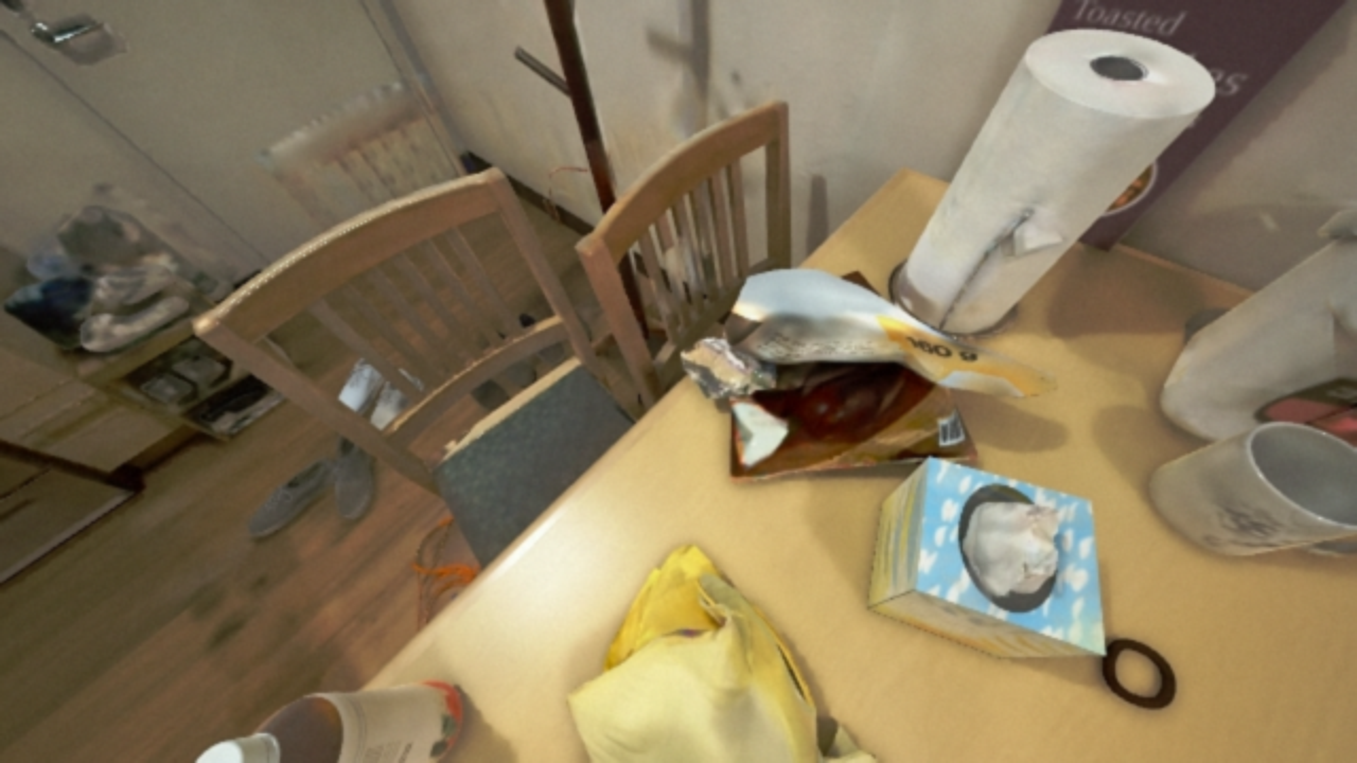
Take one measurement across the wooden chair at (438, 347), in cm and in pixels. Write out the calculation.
Real size ≈ 47.7 cm
Edges: (345, 437), (542, 248)
Apparent size = sqrt((542 - 345)^2 + (437 - 248)^2) = 273 px
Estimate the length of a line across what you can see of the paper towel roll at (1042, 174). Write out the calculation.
Real size ≈ 14.1 cm
Edges: (987, 120), (1091, 222)
Apparent size = sqrt((1091 - 987)^2 + (222 - 120)^2) = 146 px
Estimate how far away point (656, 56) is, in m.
0.999
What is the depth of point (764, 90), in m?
0.869
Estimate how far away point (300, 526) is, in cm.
132.9
